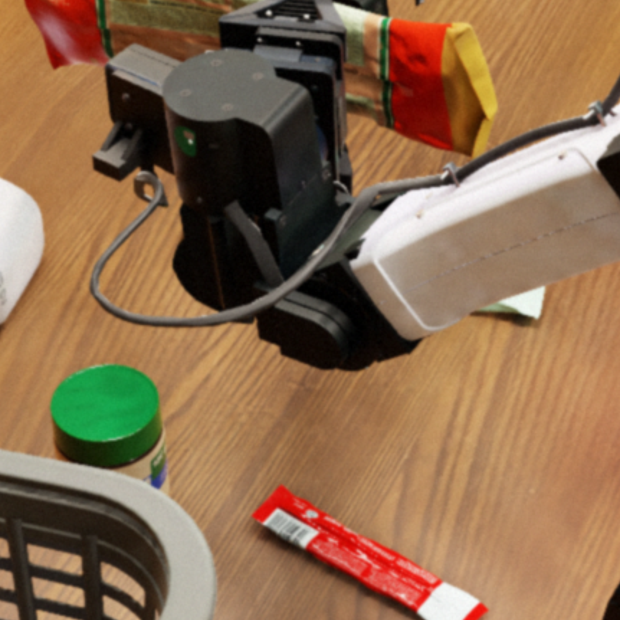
depth from camera for the red stick packet at <361, 564>
Roughly 49.5 inches
I want to know how far pixel <200, 138> is from the camera.
Roughly 39.1 inches
How much larger is the depth of pixel <15, 310> than that of pixel <189, 251>?
Roughly 15.5 inches
